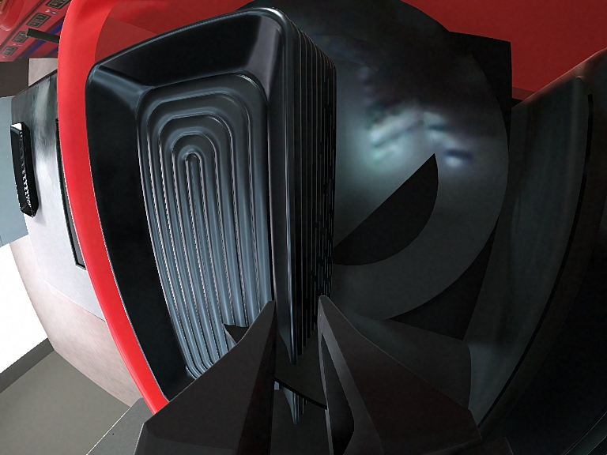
Compared with the jaws, is the black rectangular tray at (204,106) on the left or the right? -> left
How far ahead along the tool axis is the point at (326,44) from the TCP? Give it in metres. No need to be exact. -> 0.06
Please find the distance between the point at (239,285) and the gripper's fingertips. Give it in metres. No need to be exact. -> 0.03
Straight-line distance, gripper fingertips to the point at (226,350)? Give it in metres. No need to be exact. -> 0.06
